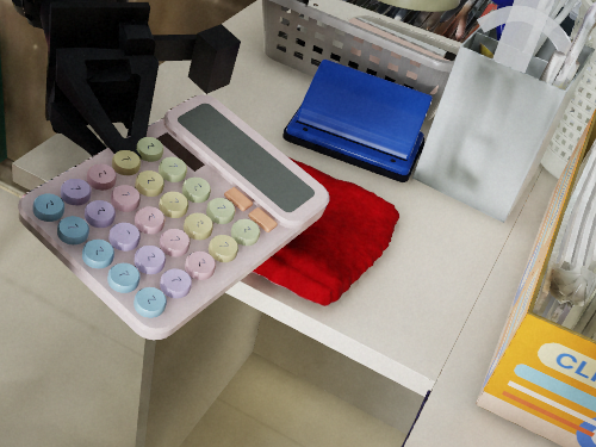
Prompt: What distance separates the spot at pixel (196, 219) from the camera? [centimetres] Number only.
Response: 49.3

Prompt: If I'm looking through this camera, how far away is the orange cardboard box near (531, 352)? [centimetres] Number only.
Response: 47.8

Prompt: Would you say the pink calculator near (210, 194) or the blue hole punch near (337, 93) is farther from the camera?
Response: blue hole punch

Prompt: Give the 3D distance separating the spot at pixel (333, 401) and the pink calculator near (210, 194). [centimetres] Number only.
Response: 97.8

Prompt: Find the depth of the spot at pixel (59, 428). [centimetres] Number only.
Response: 128.3

